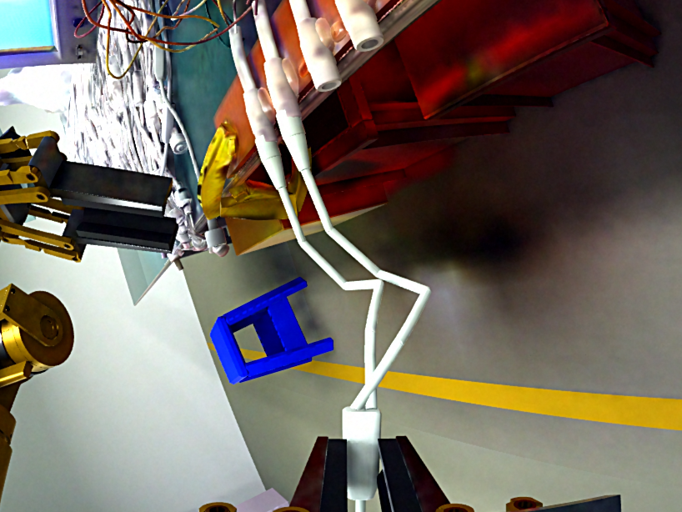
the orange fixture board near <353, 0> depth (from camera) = 152 millimeters
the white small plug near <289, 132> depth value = 218 millimeters
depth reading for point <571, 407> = 951 millimeters
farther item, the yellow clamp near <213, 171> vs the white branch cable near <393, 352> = the yellow clamp
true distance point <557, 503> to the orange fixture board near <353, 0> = 1374 millimeters
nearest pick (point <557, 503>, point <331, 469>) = point <331, 469>
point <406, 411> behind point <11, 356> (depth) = 1297 millimeters
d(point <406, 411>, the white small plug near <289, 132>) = 1569 millimeters
